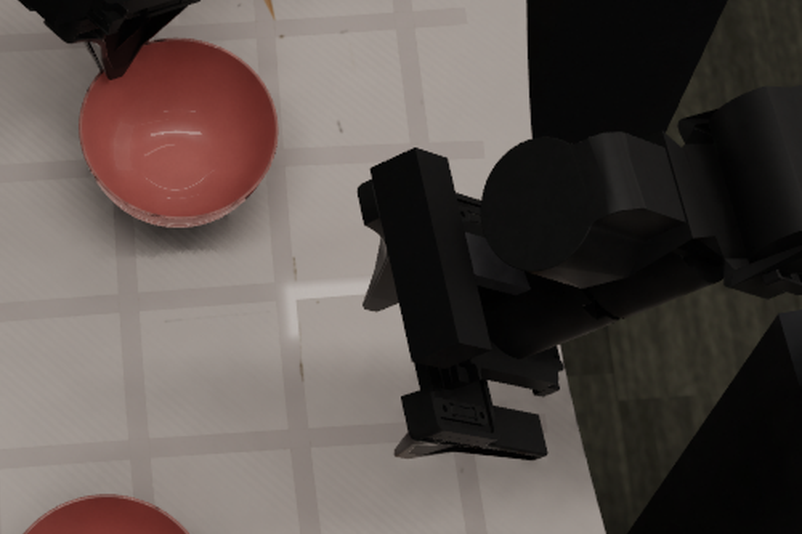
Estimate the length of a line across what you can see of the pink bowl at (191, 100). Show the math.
Real size: about 11.4 cm
Edges: (97, 182), (262, 82)
Apparent size = sqrt((262 - 97)^2 + (182 - 82)^2) = 193 px
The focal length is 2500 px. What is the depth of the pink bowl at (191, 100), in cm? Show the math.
Depth = focal length * real size / apparent size = 2500 * 11.4 / 193 = 147.7 cm
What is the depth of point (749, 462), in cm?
160.2
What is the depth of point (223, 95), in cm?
150.3
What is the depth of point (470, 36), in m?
1.56
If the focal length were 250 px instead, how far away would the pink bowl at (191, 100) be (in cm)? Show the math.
Depth = focal length * real size / apparent size = 250 * 11.4 / 193 = 14.8 cm
